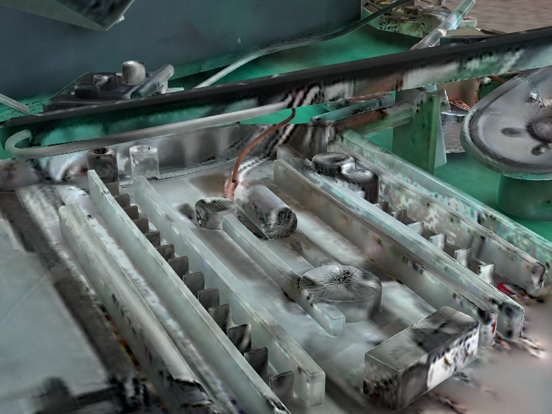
the grey cable at pixel (11, 104) farther than the long black bar at pixel (502, 57) by (centimetres) = 7
camera depth of pixel (135, 323) (centimetres) = 25
depth of pixel (412, 190) (centimetres) = 34
less depth (pixel (162, 152) vs pixel (83, 54)) = pixel (162, 152)
camera range to pixel (501, 294) (centimetres) = 27
